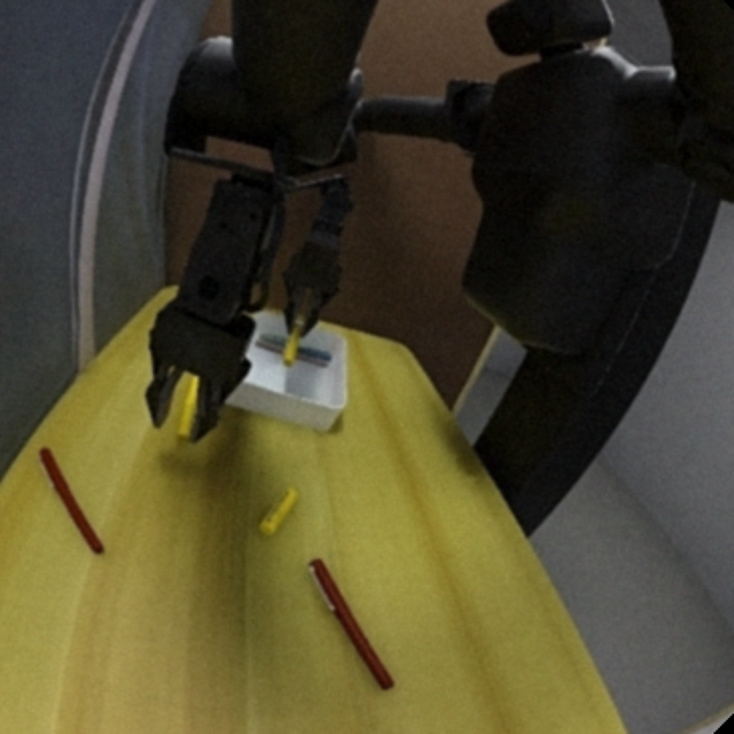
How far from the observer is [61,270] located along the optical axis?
0.315m

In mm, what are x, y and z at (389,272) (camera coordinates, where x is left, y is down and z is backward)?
(-55, -231, -857)

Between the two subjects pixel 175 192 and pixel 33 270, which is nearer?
pixel 33 270

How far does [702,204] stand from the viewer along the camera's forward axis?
0.336 metres

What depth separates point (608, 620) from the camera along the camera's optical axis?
1.067 meters

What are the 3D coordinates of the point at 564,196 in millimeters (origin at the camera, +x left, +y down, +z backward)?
(-190, -161, -280)

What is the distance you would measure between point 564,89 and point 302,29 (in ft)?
0.991

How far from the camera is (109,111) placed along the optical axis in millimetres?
274

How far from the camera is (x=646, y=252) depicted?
307 mm

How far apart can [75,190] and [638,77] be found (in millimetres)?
623

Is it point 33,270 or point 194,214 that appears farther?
point 194,214

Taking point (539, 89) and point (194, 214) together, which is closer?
point (539, 89)

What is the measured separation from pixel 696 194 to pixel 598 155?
29.7 cm

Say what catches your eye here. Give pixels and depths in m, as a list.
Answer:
- dark red fountain pen (358, 634): 0.243 m

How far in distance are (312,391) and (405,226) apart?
1.532 feet

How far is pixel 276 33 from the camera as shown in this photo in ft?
0.359

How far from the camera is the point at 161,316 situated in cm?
24.5

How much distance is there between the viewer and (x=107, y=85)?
27.3cm
